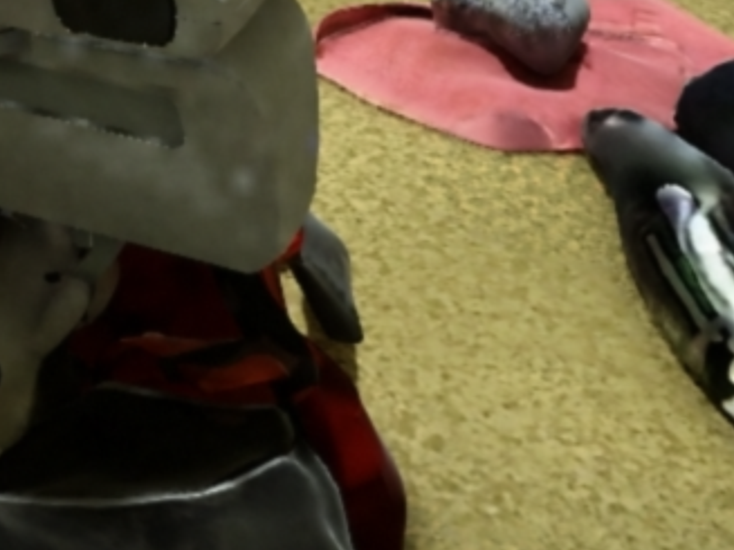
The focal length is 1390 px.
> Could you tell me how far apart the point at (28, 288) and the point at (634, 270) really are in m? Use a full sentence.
The direct distance between the point at (28, 288) and the point at (634, 270) works out to 0.324 m.
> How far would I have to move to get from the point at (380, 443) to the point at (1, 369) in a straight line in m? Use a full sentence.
As the crow flies, the point at (380, 443) to the point at (1, 369) is 0.120 m.
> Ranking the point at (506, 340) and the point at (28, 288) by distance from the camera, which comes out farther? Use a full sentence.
Of the point at (506, 340) and the point at (28, 288), the more distant from the viewpoint is the point at (506, 340).
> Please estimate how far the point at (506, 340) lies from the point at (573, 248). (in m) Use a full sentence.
Measured in 3D, the distance from the point at (506, 340) to the point at (573, 248) is 0.084 m.
